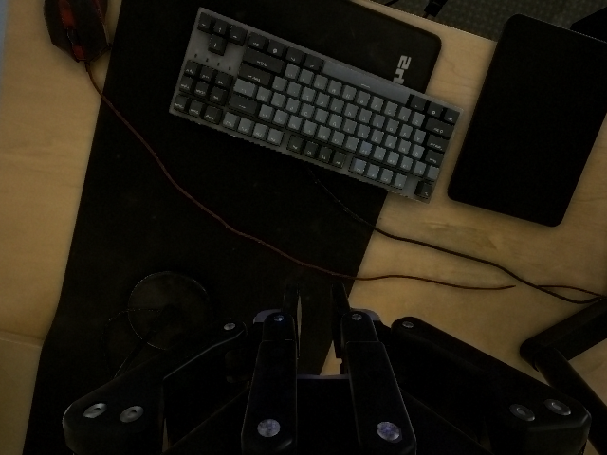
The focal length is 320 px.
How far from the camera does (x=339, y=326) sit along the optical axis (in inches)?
5.28

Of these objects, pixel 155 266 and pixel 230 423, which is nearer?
pixel 230 423

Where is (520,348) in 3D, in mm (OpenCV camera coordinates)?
(347, 193, 507)

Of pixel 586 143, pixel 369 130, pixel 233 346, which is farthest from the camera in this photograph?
pixel 586 143

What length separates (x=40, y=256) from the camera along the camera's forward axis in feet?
1.49

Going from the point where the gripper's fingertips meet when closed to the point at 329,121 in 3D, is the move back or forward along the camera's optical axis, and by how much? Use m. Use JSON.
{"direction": "forward", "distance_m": 0.229}

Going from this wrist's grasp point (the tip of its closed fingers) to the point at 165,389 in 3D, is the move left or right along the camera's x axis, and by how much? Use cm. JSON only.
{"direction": "left", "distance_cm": 4.6}

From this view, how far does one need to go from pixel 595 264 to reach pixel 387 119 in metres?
0.40

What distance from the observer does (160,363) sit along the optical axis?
9.8 cm

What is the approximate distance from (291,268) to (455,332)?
280 mm

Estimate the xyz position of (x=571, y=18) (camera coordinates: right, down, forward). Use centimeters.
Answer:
(95.7, -74.7, 113.1)

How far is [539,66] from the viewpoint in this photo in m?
0.42

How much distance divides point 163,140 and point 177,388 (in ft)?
1.31

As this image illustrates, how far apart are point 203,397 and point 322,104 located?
361mm

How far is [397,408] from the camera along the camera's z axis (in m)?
0.07

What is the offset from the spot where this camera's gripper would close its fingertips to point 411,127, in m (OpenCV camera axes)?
(0.132, -0.168, 0.237)

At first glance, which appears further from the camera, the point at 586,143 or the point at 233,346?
the point at 586,143

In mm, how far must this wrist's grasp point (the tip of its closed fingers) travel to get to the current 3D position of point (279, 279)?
303

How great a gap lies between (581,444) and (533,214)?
46.7cm

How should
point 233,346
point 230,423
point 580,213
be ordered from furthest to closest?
1. point 580,213
2. point 233,346
3. point 230,423

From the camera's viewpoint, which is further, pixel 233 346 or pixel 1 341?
pixel 1 341

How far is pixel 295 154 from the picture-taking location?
411 millimetres

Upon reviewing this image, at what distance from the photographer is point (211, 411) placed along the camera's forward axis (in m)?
0.11

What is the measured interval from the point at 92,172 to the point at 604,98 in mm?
701

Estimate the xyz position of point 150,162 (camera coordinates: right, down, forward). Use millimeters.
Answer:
(-208, -88, 432)

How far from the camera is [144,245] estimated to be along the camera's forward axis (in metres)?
0.45

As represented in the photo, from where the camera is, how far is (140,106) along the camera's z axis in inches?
16.46
